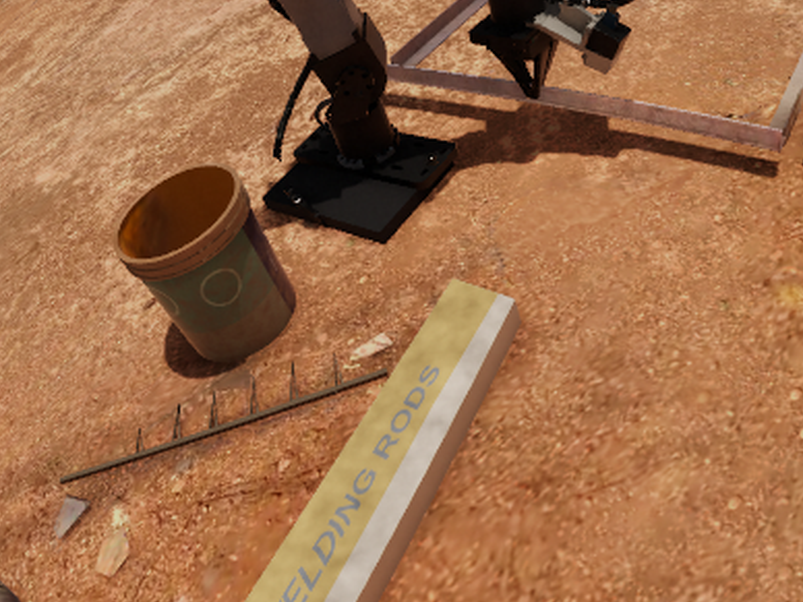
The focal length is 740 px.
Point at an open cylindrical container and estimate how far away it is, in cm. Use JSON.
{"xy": [218, 253], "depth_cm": 59.2}
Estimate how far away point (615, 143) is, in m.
0.745
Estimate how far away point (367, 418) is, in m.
0.546
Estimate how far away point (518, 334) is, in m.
0.605
